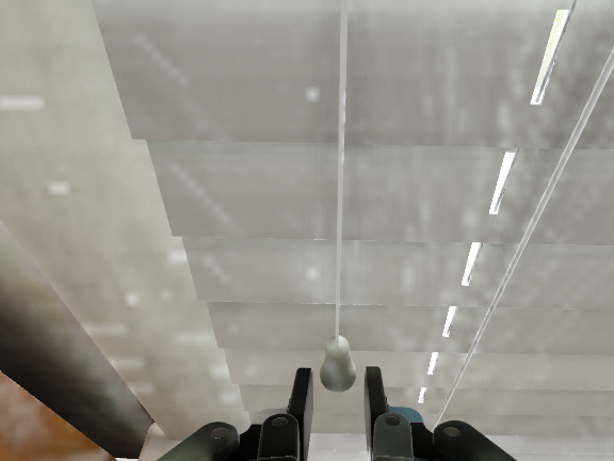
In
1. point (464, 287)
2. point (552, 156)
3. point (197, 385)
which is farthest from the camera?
point (197, 385)

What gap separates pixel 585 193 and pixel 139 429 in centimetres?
68.1

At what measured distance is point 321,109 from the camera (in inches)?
4.85

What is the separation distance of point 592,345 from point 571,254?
77 mm

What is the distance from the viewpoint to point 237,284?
0.19 metres

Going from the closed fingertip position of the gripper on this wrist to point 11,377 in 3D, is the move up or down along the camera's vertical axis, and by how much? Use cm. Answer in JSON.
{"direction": "down", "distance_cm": 10.4}

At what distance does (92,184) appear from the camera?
21.5 centimetres

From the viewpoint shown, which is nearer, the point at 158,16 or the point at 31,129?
the point at 158,16

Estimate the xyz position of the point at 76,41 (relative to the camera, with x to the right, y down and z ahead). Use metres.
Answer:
(-0.083, -0.069, 0.165)

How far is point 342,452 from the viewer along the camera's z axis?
37.2 cm

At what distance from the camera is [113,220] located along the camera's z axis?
232mm

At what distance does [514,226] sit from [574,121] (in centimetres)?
4.5

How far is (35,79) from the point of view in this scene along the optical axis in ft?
0.58

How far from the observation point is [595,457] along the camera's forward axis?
1.162ft

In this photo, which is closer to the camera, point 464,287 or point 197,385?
point 464,287

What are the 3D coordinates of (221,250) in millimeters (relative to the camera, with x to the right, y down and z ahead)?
(-34, 8, 179)

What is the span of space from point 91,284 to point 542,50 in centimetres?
26.6

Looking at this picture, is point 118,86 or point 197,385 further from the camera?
point 197,385

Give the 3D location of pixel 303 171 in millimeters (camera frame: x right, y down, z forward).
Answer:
(-1, -20, 145)

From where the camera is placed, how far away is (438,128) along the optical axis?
0.12 m

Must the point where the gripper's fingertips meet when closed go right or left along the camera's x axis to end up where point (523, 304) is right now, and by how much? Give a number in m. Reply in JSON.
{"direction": "right", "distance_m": 0.083}

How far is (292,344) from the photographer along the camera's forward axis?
0.23 m

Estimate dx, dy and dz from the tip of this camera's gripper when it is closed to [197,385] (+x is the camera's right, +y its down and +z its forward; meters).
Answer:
(-0.103, 0.059, 0.178)

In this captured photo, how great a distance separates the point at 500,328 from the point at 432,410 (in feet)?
0.35

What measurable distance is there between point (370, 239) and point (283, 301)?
0.06m

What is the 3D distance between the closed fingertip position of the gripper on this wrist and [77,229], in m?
0.16

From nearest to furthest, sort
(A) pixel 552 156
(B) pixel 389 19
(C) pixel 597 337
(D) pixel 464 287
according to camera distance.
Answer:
(B) pixel 389 19 < (A) pixel 552 156 < (D) pixel 464 287 < (C) pixel 597 337
